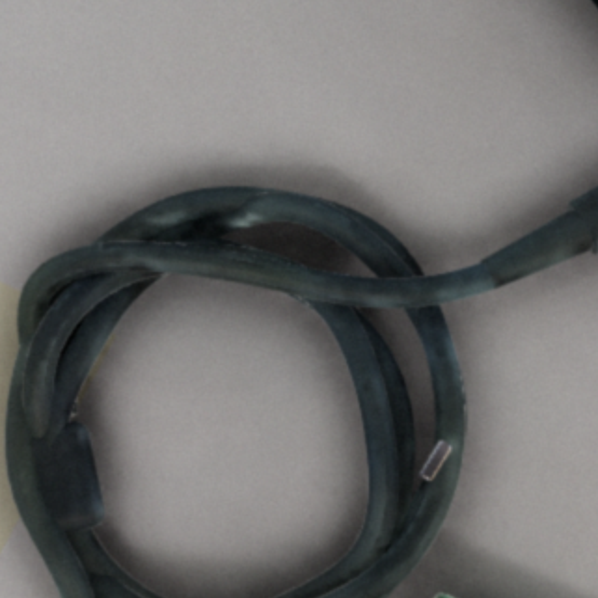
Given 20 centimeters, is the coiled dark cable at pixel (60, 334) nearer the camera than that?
No

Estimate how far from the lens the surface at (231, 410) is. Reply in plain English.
About 25.2 centimeters.

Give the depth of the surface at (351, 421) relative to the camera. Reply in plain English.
About 25.2 centimeters from the camera.

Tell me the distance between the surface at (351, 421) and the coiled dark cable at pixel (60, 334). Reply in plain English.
About 4.6 centimeters, straight-line.

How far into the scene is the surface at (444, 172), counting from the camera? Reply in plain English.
Estimated at 25.9 centimeters.

